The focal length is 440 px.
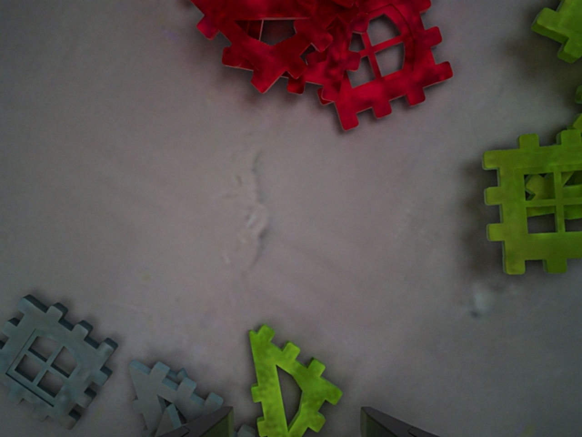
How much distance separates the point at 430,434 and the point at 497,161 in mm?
104

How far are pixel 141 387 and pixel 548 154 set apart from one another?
198 millimetres

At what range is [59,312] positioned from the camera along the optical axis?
0.204 meters

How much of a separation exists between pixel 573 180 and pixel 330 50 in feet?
0.364

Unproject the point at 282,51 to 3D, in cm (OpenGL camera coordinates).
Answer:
(-0.3, 6.4, -16.9)

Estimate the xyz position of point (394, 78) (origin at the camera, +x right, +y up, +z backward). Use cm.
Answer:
(4.2, 5.7, -18.1)

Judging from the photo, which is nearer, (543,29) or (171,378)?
(543,29)

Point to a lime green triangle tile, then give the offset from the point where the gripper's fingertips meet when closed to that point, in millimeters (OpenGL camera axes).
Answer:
(272, 400), offset (-11, 0, -14)

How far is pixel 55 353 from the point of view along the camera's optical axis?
0.684ft

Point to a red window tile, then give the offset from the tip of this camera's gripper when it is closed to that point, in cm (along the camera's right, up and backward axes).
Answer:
(382, 89), offset (3.5, 13.5, 0.2)

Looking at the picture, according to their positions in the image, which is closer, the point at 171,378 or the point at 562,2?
the point at 562,2

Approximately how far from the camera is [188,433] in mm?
141

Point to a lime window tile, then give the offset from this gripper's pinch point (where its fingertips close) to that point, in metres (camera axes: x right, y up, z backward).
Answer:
(536,161), offset (0.092, 0.104, 0.014)

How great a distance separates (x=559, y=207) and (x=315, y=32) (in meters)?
0.114

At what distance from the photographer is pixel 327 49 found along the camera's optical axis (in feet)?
0.592

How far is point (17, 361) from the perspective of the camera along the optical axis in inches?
8.28

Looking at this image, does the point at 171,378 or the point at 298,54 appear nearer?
the point at 298,54

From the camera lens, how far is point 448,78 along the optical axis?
7.17 inches

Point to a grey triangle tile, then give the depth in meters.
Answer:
(156,381), 0.201 meters

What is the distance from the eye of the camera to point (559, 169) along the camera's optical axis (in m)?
0.169

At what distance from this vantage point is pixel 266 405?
19.8 cm
